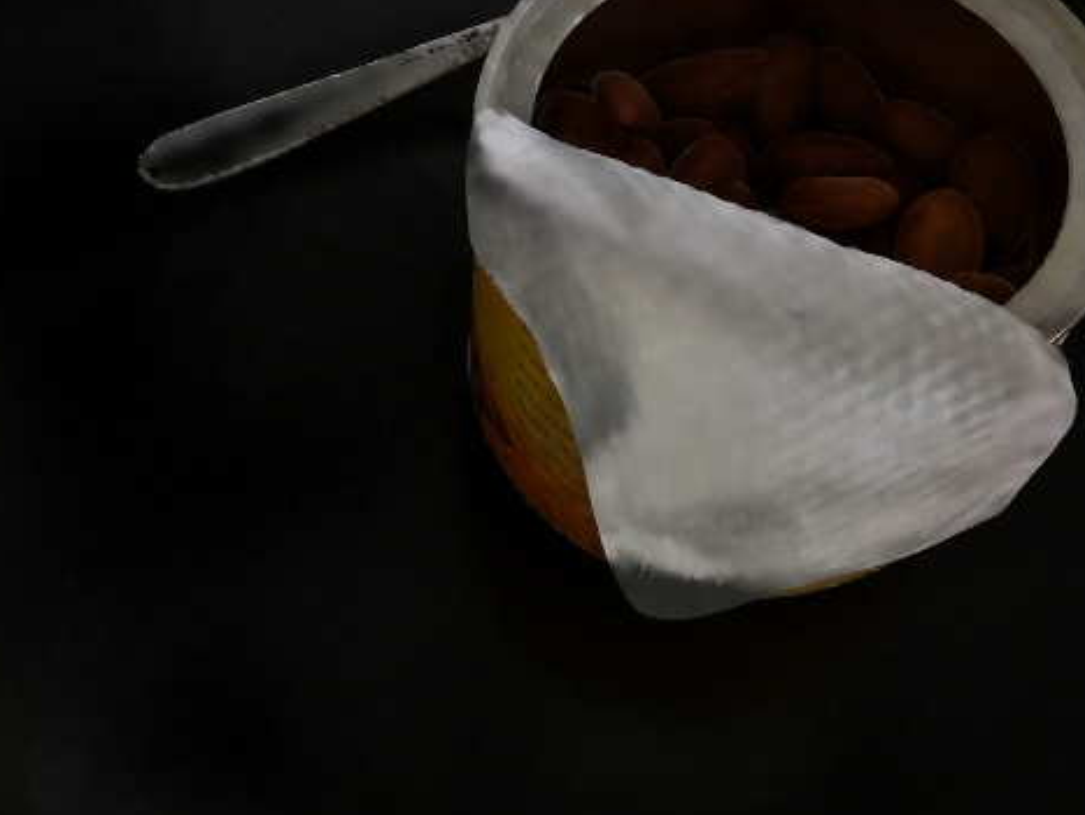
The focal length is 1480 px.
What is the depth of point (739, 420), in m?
0.17
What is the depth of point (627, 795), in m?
0.21
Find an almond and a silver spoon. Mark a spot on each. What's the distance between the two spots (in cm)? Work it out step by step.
Almond: pixel (825, 161), depth ≈ 21.9 cm
Silver spoon: pixel (213, 154), depth ≈ 27.0 cm
Gap in the image plane ≈ 9.7 cm
Depth gap = 27.0 - 21.9 = 5.1 cm
Straight-line distance = √(gap in the image plane² + depth gap²) = √(9.7² + 5.1²) = 11.0 cm
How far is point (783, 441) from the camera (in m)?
0.17
